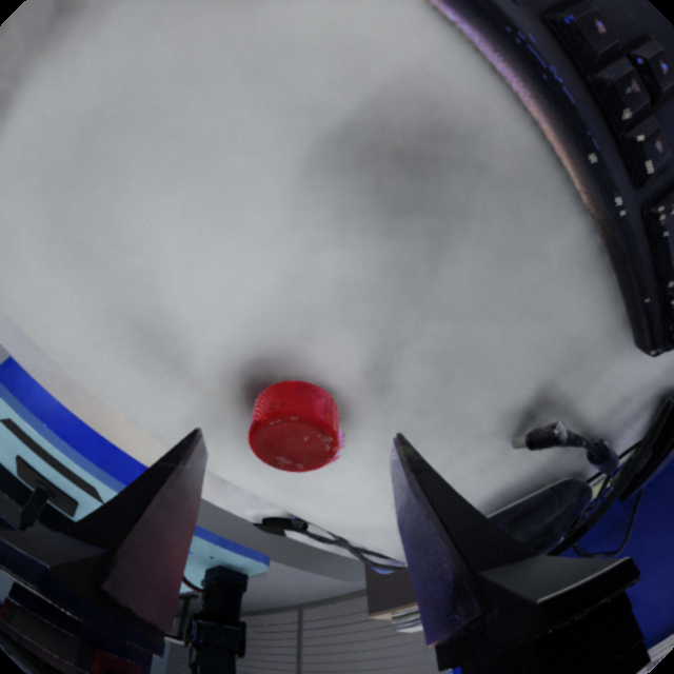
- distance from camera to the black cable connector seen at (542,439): 10.9 centimeters
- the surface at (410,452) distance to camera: 9.1 centimeters
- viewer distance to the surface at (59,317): 9.2 centimeters
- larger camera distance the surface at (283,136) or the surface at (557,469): The surface at (557,469)
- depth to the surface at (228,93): 6.3 centimeters
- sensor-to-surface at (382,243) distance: 8.5 centimeters
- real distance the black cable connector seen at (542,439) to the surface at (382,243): 10.4 centimeters
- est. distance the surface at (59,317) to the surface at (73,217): 4.3 centimeters
